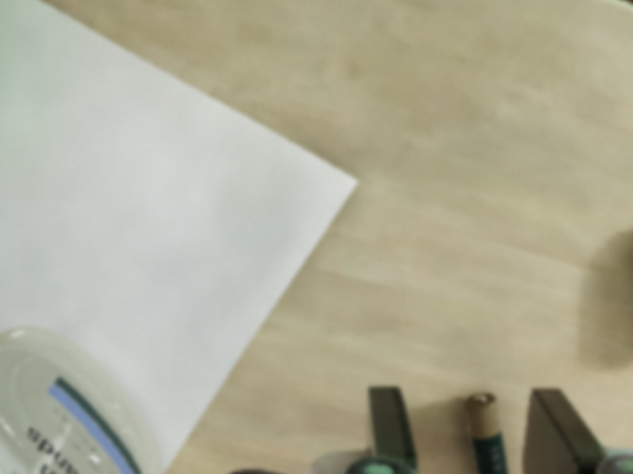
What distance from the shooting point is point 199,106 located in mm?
288

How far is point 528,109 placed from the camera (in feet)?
0.942

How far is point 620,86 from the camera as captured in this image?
284mm

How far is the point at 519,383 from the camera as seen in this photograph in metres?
0.312

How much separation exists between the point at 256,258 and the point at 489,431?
0.393 feet

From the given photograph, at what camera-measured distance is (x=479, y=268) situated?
302 millimetres

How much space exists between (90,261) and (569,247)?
19.6 cm

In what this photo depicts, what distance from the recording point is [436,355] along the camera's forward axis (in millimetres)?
310

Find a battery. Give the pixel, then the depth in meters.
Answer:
(491, 456), 0.304 meters

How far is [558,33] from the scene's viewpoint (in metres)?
0.280

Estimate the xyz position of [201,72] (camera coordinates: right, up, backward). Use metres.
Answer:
(-0.044, 0.064, -0.286)

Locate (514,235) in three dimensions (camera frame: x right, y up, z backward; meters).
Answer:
(0.080, 0.002, -0.298)

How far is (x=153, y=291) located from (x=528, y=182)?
15.8cm

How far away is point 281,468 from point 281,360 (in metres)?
0.052

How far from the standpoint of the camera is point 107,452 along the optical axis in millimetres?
262
